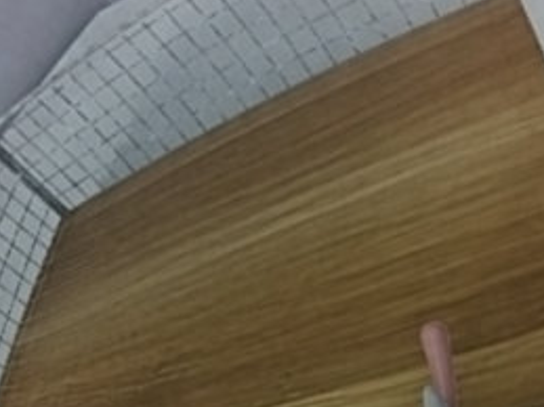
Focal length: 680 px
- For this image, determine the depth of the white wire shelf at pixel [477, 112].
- 22.4cm
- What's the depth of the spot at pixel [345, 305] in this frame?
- 20.1cm
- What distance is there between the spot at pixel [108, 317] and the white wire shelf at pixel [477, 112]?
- 17.3cm
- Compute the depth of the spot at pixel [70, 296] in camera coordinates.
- 32.0cm
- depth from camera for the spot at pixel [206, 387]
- 21.6cm
